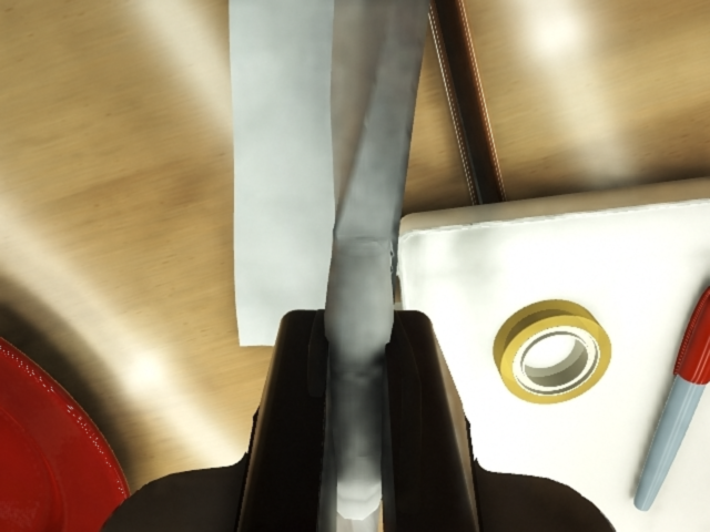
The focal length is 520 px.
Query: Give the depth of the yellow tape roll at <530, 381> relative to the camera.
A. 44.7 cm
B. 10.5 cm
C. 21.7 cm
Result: C.
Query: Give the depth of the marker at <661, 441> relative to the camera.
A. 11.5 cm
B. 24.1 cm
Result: B.
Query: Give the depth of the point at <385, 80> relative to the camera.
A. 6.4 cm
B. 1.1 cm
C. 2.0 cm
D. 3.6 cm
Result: A.
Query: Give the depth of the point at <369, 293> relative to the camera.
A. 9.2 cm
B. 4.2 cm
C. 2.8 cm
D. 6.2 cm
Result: D.
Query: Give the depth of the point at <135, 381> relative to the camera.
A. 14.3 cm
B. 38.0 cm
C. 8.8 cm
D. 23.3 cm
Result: D.
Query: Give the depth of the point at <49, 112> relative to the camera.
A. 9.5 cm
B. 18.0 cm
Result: B.
